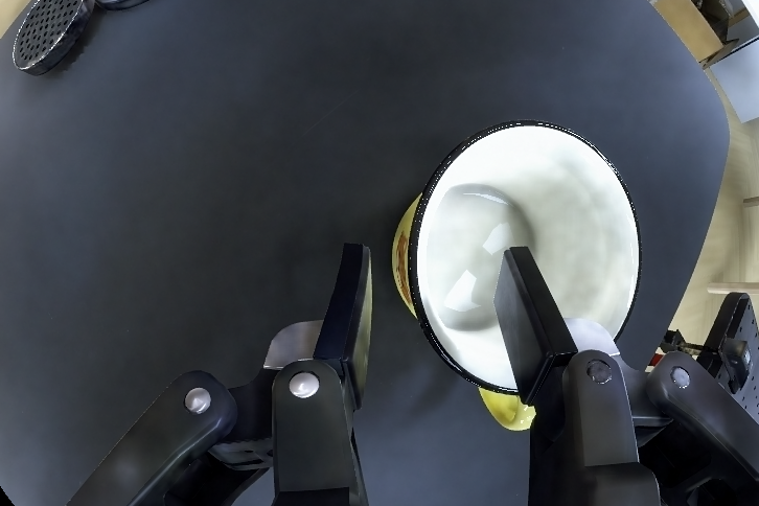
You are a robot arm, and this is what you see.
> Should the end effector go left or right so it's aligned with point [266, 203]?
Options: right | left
left
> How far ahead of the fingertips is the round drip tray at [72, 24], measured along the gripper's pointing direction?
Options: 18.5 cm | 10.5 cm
10.5 cm
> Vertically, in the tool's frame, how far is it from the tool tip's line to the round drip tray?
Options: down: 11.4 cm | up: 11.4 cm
up: 11.4 cm
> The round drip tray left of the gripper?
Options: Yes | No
Yes
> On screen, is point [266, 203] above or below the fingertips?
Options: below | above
above
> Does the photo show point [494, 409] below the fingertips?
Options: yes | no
yes
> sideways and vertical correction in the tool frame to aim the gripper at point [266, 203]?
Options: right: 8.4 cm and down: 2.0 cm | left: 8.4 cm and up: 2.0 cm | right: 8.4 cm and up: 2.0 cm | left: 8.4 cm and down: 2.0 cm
left: 8.4 cm and down: 2.0 cm
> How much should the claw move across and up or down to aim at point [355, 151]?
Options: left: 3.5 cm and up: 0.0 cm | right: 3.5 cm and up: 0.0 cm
left: 3.5 cm and up: 0.0 cm
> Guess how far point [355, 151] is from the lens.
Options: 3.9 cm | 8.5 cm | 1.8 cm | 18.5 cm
18.5 cm
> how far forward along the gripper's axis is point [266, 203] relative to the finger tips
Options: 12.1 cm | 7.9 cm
7.9 cm
